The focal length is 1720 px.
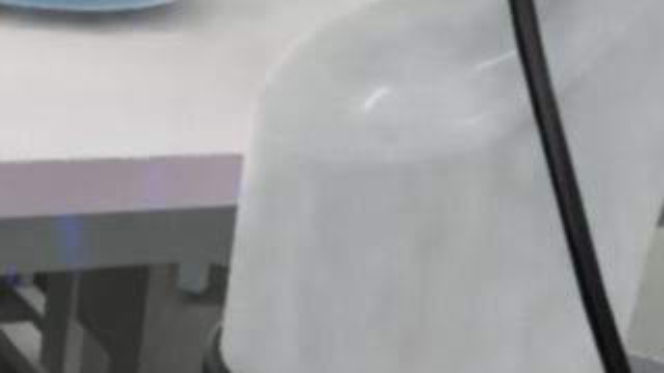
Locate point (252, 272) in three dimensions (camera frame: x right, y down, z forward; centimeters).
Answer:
(-2.0, 2.2, 44.6)

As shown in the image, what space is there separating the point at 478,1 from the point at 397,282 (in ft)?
0.24

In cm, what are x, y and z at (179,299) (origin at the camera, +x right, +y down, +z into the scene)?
(-21.4, 16.0, 246.1)

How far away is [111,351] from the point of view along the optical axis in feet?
6.41

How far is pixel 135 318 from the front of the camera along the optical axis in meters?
1.89

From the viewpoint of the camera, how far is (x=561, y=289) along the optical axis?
0.42 meters

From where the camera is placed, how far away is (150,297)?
186.7 centimetres

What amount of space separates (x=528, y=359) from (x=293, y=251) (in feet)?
0.21

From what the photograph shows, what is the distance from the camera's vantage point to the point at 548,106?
345 mm

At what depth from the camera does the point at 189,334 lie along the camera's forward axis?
7.721ft

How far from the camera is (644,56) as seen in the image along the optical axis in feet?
1.32

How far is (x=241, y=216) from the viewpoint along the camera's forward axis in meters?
0.46

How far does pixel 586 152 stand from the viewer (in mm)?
409

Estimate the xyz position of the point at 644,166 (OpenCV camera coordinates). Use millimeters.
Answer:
(77, -5, 422)
